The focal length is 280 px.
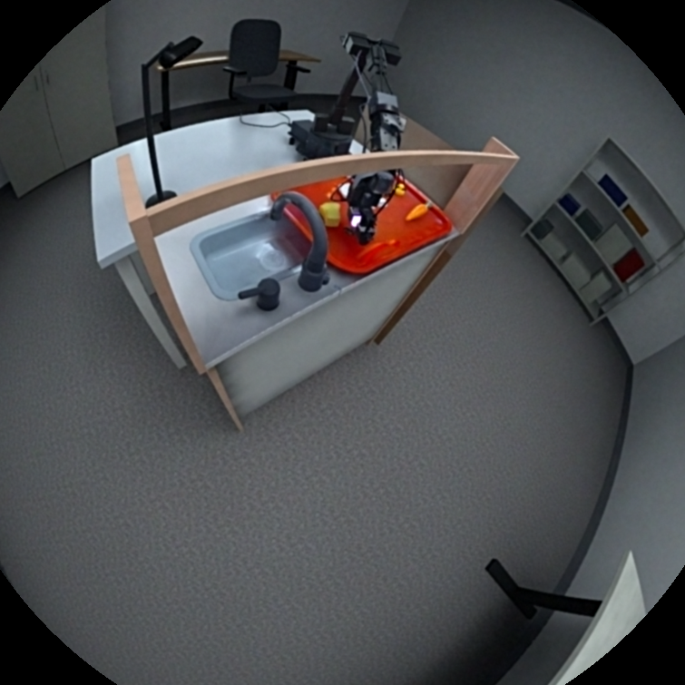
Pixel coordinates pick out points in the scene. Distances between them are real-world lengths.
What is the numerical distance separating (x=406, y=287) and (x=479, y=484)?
102.7 cm

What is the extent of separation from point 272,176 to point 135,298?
0.641 meters

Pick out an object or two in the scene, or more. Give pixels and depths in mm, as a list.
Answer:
- tap knob (266, 287): 404 mm

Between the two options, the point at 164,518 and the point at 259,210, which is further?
the point at 164,518

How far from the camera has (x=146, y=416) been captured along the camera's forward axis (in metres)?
0.918

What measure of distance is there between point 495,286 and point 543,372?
713 mm

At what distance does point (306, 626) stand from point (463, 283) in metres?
2.057

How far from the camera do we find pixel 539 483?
4.061ft

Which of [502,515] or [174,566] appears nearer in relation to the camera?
[174,566]

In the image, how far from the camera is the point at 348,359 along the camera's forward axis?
1.273 metres

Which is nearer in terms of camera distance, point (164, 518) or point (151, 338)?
point (164, 518)

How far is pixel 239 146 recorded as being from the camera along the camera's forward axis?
0.648m

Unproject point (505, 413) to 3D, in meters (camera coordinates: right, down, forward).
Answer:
(0.920, 0.400, 1.380)

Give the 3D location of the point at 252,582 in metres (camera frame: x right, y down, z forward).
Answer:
(-0.334, 0.901, 0.753)

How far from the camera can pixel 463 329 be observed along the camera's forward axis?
5.092ft

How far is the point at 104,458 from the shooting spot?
784 mm

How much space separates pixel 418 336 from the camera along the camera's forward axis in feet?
4.722

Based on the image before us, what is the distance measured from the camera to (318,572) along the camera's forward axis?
836 millimetres
